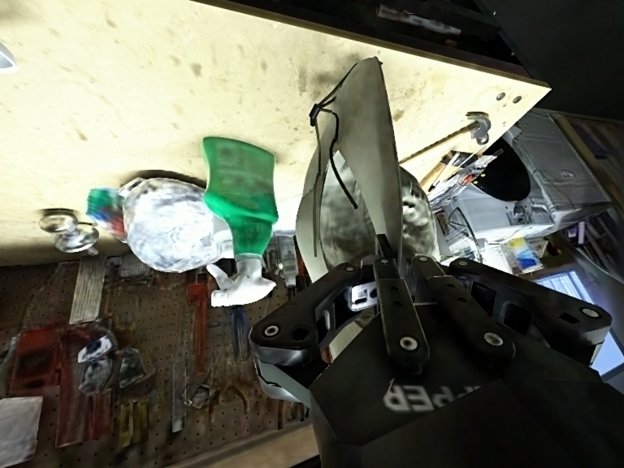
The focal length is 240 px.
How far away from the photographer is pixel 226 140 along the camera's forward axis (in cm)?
42.1

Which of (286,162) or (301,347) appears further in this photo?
(286,162)

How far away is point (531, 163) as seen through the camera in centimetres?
133.1

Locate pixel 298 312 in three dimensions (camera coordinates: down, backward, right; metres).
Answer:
(0.029, -0.092, -0.003)

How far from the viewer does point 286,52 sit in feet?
1.02

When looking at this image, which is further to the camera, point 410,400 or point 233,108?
point 233,108

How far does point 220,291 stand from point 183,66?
0.905 feet

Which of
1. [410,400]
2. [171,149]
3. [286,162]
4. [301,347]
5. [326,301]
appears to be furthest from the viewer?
[286,162]

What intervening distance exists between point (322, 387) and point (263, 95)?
386 mm

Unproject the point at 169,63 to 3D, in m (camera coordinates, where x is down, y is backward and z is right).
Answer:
(-0.200, -0.319, -0.158)

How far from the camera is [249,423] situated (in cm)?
62.9

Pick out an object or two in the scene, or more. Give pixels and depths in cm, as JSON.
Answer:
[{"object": "metal door knob", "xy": [70, 240], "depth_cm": 56.4}, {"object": "green spray bottle", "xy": [233, 166], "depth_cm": 40.6}, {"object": "hammer", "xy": [481, 127], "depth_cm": 43.1}]

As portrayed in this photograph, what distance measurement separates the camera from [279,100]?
0.37 metres

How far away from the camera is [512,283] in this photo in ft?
0.29

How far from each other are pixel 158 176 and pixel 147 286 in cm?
38.1

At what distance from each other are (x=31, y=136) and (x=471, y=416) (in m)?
0.55

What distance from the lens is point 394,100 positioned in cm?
38.4

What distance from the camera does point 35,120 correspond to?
0.38 m
